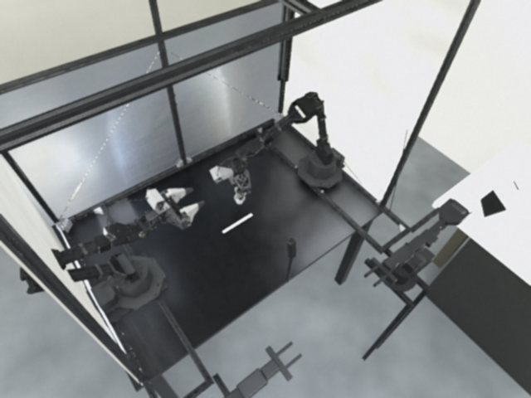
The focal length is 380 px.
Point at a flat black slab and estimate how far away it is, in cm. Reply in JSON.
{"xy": [490, 204], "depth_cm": 172.3}
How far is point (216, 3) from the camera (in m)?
2.59
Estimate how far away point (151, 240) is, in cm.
156.8
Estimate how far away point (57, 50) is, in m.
2.17
